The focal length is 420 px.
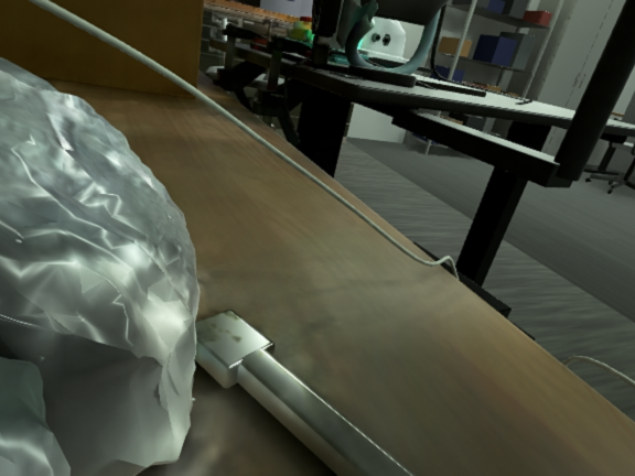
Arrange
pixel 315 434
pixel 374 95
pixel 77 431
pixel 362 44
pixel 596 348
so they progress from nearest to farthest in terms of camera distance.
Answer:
pixel 77 431, pixel 315 434, pixel 374 95, pixel 362 44, pixel 596 348

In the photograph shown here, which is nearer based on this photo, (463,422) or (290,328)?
(463,422)

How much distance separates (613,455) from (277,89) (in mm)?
693

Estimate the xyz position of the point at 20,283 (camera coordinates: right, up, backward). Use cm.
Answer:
(-6.2, -0.9, -8.5)

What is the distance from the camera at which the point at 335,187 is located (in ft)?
1.377

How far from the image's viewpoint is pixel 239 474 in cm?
13.3

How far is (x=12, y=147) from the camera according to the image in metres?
0.112

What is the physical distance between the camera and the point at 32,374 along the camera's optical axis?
0.079 m

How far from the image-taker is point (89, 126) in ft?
0.529

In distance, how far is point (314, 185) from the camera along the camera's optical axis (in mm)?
412

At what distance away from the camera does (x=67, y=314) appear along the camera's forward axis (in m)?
0.093

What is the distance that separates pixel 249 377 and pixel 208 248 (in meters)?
0.119

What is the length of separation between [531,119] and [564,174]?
1.250ft

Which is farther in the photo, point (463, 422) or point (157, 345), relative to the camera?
point (463, 422)

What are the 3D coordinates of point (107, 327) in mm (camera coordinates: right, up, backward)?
(-50, -21, -99)

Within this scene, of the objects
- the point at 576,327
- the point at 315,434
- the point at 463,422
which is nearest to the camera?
the point at 315,434

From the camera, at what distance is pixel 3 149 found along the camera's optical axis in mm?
108

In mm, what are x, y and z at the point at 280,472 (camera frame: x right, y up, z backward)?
(-12, -76, -136)

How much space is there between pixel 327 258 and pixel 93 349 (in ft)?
0.640

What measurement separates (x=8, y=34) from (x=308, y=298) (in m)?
0.628

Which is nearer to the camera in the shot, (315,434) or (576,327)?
(315,434)

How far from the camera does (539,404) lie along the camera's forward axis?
0.193m
